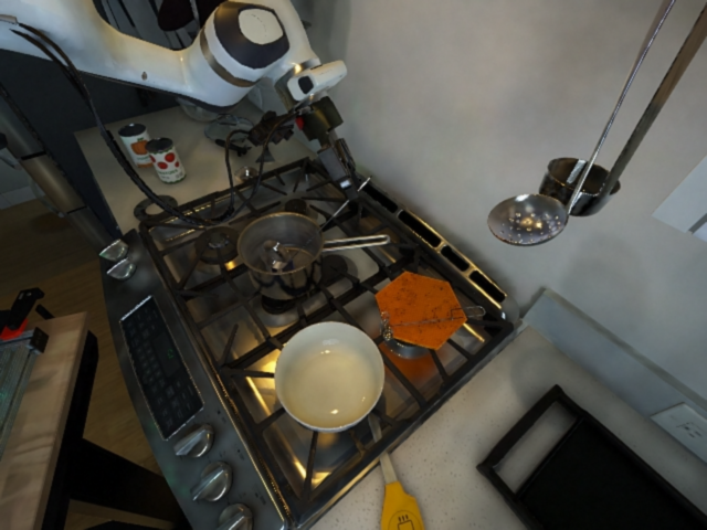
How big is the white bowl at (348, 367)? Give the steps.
Physical size ~ 18.0 cm
Edges: (290, 415), (368, 336)
Apparent size = sqrt((368 - 290)**2 + (415 - 336)**2) = 111 px
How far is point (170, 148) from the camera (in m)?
0.951
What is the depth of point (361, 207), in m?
0.902
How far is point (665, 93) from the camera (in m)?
0.282
